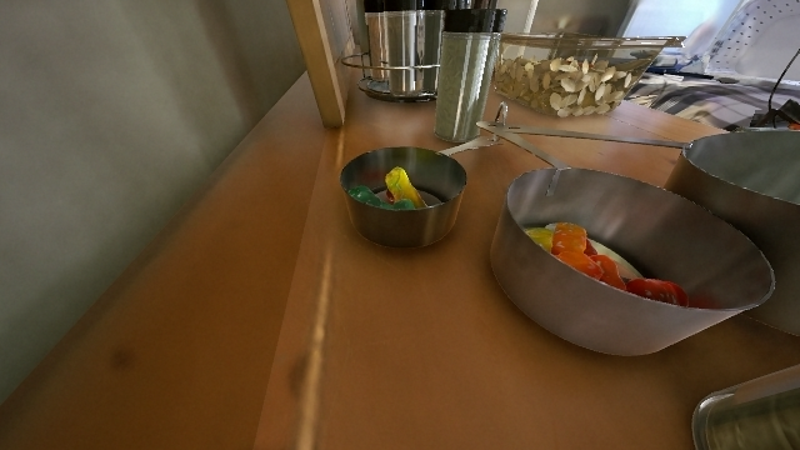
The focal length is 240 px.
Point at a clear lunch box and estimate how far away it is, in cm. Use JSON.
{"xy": [519, 79], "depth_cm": 30.4}
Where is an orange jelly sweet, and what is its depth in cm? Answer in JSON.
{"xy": [570, 240], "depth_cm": 9.8}
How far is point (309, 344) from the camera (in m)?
0.08
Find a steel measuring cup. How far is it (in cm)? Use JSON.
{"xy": [701, 269], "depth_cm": 8.4}
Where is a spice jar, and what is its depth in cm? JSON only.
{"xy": [460, 106], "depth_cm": 19.5}
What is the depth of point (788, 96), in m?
1.12
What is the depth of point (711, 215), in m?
0.08
